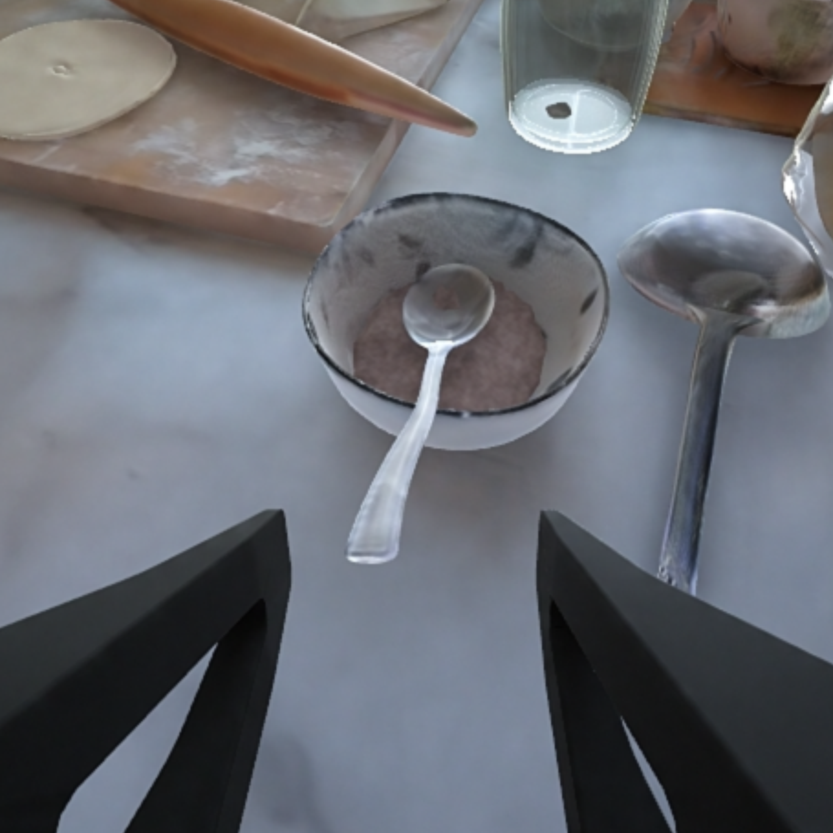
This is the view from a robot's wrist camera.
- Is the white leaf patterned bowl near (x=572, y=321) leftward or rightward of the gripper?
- Right, judging by the image.
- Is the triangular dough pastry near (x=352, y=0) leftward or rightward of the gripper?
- Left, judging by the image.
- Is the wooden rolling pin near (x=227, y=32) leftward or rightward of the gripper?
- Left, judging by the image.
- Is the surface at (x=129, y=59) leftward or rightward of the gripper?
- Left, judging by the image.
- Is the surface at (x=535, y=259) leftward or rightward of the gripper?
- Right, judging by the image.
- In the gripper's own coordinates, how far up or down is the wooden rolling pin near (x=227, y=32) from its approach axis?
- It's 9.3 cm up.
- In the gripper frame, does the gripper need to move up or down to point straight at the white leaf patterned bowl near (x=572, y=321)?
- You'd move down.
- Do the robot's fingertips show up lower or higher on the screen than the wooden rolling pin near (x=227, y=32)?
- In the 2D image, the robot's fingertips appear lower than the wooden rolling pin near (x=227, y=32).
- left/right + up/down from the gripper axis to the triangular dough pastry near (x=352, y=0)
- The gripper should go 5.6 cm left and 11.4 cm up.
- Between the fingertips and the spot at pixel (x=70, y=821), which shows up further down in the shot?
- The spot at pixel (x=70, y=821) is further down in the shot.
